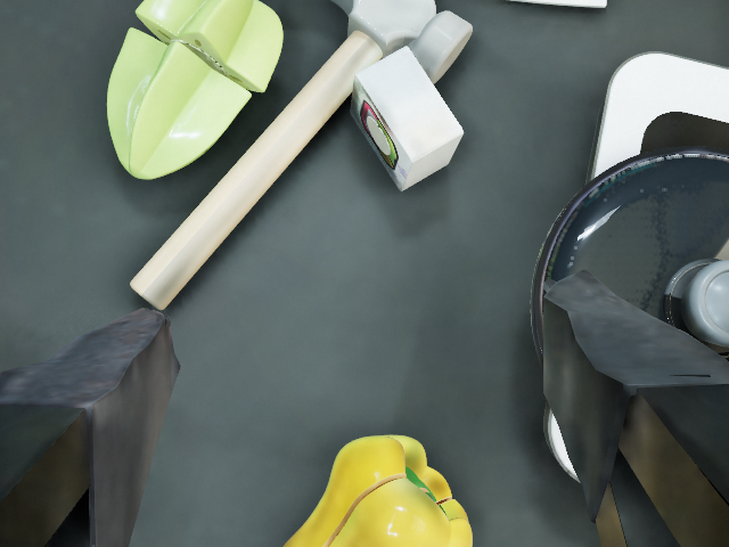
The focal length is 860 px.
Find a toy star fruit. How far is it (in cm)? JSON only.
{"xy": [186, 114], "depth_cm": 29.6}
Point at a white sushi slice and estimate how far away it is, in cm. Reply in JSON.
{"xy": [390, 106], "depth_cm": 29.2}
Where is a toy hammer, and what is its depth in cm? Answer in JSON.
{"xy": [194, 243], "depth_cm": 30.0}
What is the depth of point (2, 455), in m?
0.081
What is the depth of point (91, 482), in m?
0.093
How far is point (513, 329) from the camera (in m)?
0.318
